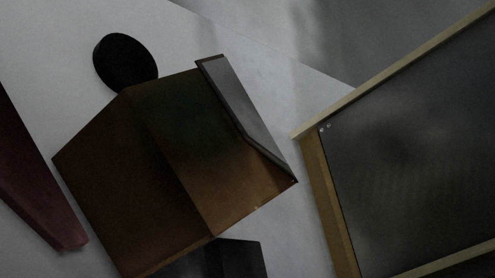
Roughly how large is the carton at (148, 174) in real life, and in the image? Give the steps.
Physical size ≈ 20.6 cm
Endpoints: (83, 212), (258, 112)
Apparent size = √((258 - 83)² + (212 - 112)²) = 202 px
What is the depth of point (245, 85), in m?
0.895
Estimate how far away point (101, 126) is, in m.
0.538
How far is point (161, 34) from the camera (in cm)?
81.1
